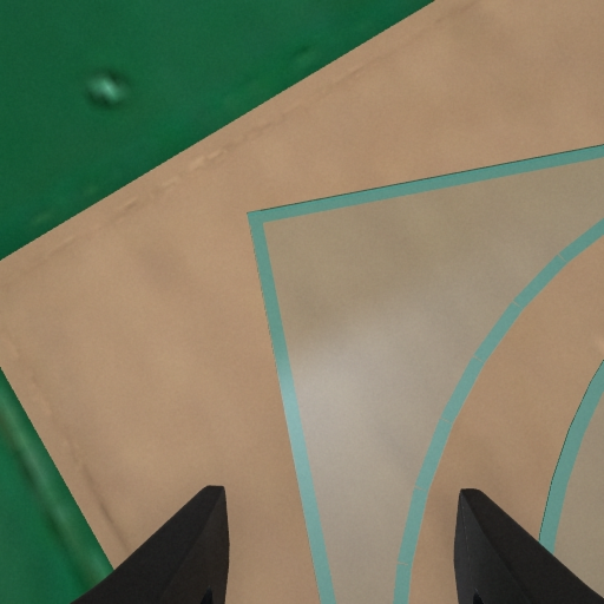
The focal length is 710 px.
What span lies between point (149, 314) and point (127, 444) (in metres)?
0.023

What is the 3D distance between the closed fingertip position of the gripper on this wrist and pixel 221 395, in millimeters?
30

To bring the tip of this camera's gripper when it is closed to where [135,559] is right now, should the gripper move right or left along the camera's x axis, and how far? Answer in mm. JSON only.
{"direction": "left", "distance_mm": 25}

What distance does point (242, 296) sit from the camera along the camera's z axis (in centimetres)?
12.7

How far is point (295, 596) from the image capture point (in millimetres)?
114

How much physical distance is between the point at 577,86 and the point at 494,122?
0.018 metres

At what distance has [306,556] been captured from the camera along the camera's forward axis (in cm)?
11.6

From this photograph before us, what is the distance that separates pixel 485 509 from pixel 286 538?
0.037 meters

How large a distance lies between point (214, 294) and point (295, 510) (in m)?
0.040

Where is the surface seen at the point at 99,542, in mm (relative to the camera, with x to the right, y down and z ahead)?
(-34, 40, 117)

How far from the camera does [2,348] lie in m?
0.126

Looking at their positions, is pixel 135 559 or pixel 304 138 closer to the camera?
pixel 135 559

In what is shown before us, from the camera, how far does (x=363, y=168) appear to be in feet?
0.435

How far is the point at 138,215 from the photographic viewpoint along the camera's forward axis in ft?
0.431

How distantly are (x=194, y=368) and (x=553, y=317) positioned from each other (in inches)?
2.52

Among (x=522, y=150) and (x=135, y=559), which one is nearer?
(x=135, y=559)

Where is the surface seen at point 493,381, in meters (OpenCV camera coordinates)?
(0.033, 0.014, 0.122)

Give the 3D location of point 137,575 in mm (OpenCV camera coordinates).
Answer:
(-18, 29, 76)

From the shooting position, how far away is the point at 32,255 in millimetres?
130

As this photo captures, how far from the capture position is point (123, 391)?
0.405 ft

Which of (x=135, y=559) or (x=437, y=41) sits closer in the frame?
(x=135, y=559)

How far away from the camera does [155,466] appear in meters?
0.120

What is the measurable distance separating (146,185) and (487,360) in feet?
0.230

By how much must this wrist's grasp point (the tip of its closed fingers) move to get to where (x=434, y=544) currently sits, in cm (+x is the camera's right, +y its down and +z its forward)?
(1.6, 0.6, 0.7)

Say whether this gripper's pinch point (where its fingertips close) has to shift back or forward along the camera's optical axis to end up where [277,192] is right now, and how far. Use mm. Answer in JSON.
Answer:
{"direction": "forward", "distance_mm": 23}
